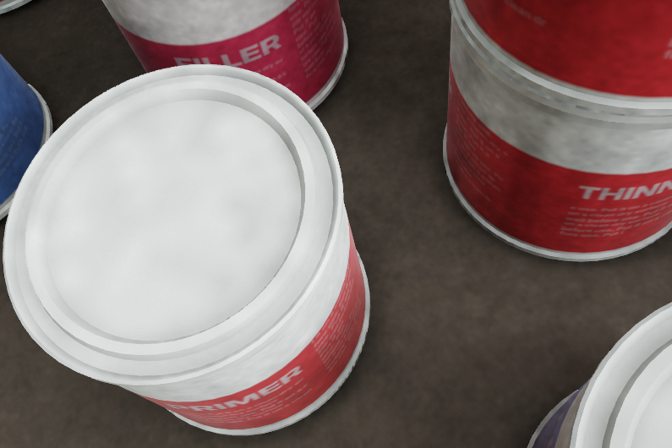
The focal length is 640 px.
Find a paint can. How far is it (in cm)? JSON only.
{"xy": [256, 284], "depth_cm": 18.5}
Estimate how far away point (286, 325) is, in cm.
17.6
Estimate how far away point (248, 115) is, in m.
0.21
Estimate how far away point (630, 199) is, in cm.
22.4
